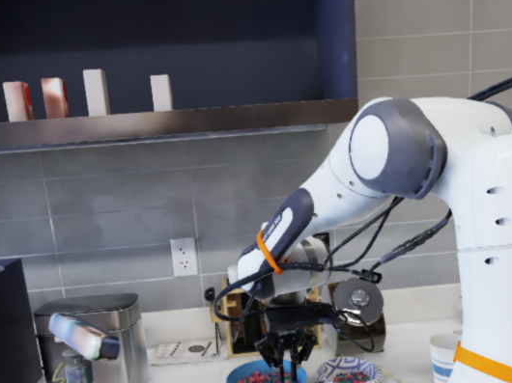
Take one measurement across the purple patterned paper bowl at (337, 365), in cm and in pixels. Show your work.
Real span: about 14.7 cm
Edge pixels: (317, 376), (382, 376)
Span in pixels = 382 - 317 = 65 px
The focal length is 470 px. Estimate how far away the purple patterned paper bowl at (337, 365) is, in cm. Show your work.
Depth = focal length * real span / span in pixels = 470 * 14.7 / 65 = 106.3 cm
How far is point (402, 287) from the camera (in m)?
1.42
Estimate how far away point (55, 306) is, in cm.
113.2
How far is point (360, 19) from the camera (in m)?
1.26
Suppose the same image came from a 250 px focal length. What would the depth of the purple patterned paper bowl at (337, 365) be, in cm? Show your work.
Depth = focal length * real span / span in pixels = 250 * 14.7 / 65 = 56.5 cm
